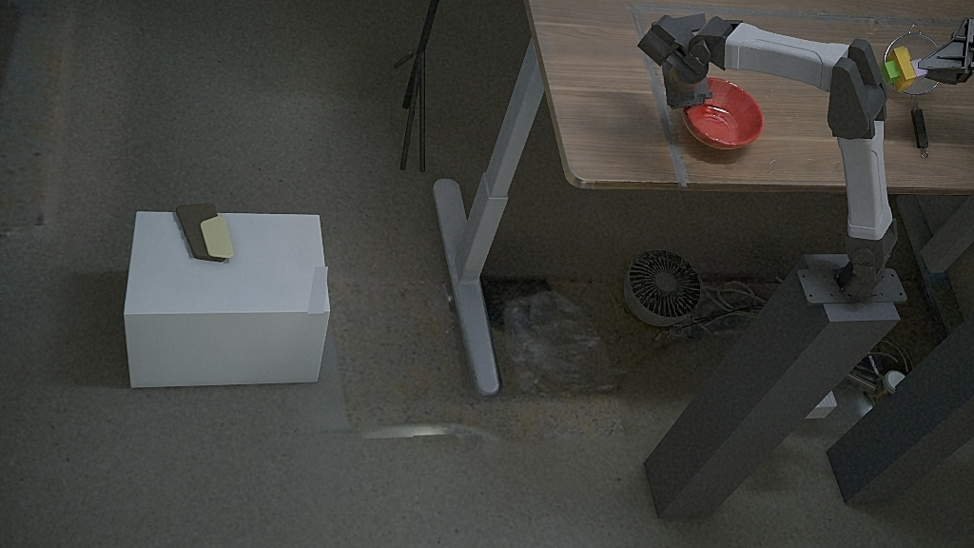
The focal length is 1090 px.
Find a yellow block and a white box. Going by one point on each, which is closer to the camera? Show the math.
Yellow block: at (895, 74), depth ≈ 199.9 cm
White box: at (203, 328), depth ≈ 229.0 cm
Depths: 199.9 < 229.0
Closer: yellow block
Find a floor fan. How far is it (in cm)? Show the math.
Location: (645, 286)
Edge pixels: (623, 287), (701, 287)
Span in pixels = 701 − 623 = 78 px
Physical span ≈ 21.4 cm
Depth = focal length × physical span ÷ span in pixels = 1090 × 21.4 ÷ 78 = 299.1 cm
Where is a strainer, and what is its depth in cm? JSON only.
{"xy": [921, 133], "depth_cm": 215.7}
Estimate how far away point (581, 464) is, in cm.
258.4
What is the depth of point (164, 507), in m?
2.309
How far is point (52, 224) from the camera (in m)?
2.649
